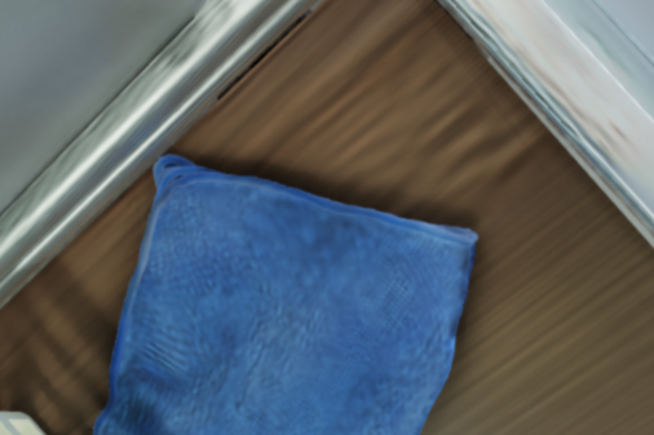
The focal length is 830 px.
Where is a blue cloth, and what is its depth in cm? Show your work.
Location: (304, 303)
Edge pixels: (121, 313), (439, 392)
Size in pixels = sqrt((439 - 121)^2 + (392 - 313)^2) = 328 px
True size ≈ 10.1 cm
Distance = focal length * true size / size in pixels = 830 * 10.1 / 328 = 25.6 cm
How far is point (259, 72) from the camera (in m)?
0.253
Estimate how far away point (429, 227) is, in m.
0.234
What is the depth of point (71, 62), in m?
0.187
